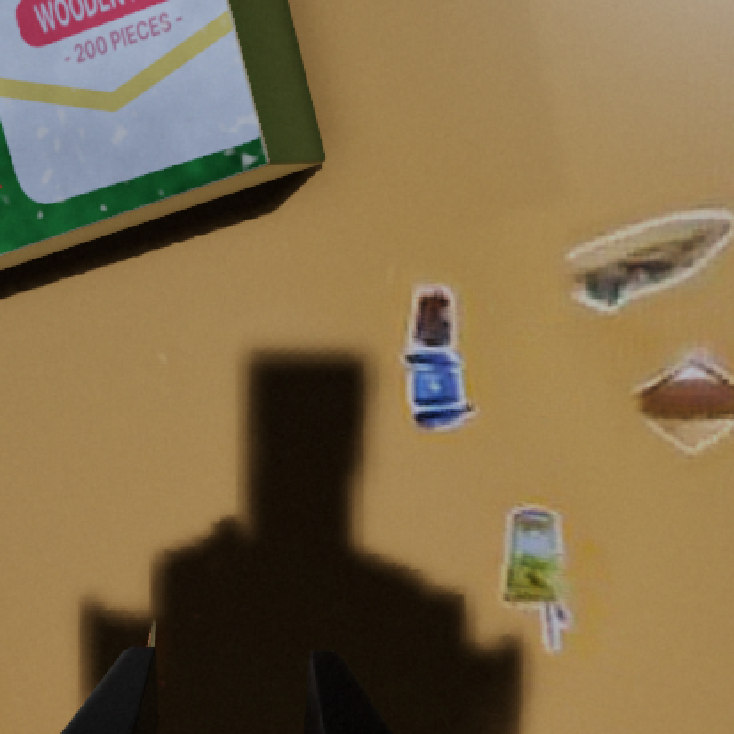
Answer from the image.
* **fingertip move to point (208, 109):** 0.6 centimeters to the left, then 4.2 centimeters up, then 9.9 centimeters forward
